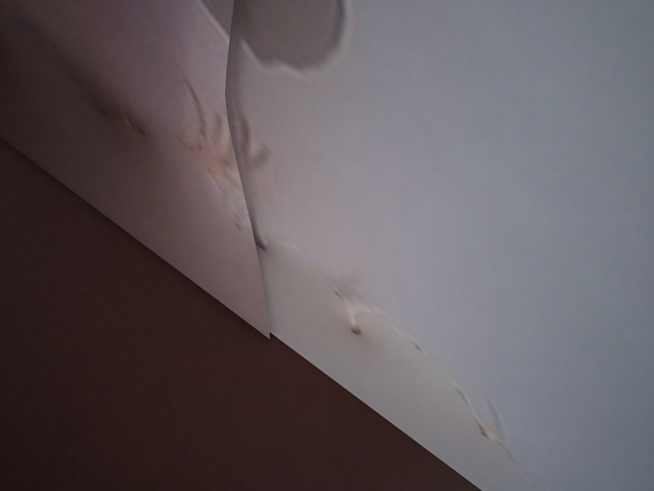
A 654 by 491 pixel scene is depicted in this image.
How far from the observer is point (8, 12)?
289mm

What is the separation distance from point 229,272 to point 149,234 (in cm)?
3.1

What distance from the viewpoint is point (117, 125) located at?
297mm

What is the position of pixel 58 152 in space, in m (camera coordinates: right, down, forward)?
(-0.076, -0.026, 0.334)

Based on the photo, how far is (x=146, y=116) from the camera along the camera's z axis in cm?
28.4

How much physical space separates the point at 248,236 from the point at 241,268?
0.057 feet

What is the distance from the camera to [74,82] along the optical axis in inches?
11.59

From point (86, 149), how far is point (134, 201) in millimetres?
19

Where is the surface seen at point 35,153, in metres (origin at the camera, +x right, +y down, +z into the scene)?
(-0.085, -0.027, 0.345)

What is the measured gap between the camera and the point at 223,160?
10.83 inches

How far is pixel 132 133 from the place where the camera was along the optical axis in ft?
0.968

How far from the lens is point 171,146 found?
28.7cm

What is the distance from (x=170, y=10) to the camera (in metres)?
0.244

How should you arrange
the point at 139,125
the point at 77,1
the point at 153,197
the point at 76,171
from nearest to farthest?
the point at 77,1 → the point at 139,125 → the point at 153,197 → the point at 76,171

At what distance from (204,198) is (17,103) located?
0.070 metres

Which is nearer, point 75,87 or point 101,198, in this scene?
point 75,87

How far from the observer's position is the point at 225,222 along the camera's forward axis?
0.976 feet

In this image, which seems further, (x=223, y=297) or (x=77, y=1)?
(x=223, y=297)

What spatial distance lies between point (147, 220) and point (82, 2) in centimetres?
8.0

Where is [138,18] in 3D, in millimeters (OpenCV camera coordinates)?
(-40, -49, 254)

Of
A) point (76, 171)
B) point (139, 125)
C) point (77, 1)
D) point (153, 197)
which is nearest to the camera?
point (77, 1)

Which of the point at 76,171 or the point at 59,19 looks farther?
the point at 76,171
